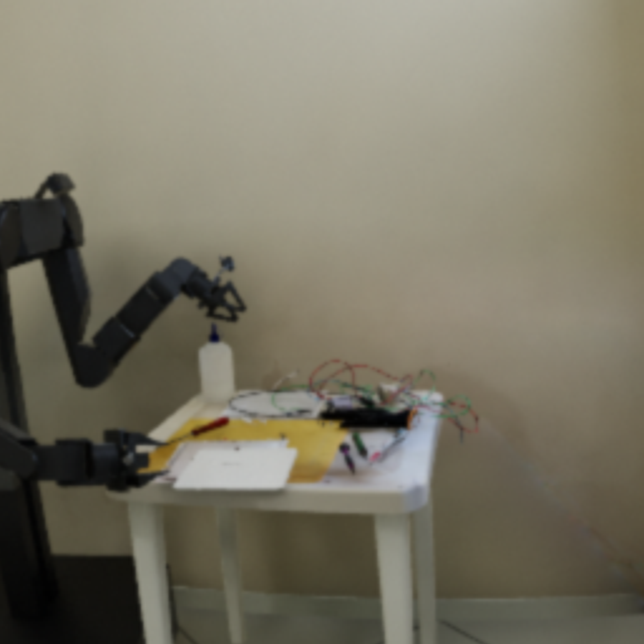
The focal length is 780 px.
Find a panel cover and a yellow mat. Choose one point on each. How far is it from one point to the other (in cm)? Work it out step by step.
Panel cover: pixel (257, 471), depth ≈ 132.9 cm
Yellow mat: pixel (310, 456), depth ≈ 141.9 cm
Gap across the image ≈ 9.3 cm
Depth gap = 141.9 - 132.9 = 9.0 cm
Straight-line distance = sqrt(gap across the image^2 + depth gap^2) = sqrt(9.3^2 + 9.0^2) = 12.9 cm
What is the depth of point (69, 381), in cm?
217.2
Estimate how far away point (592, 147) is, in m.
1.781
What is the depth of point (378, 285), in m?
1.944
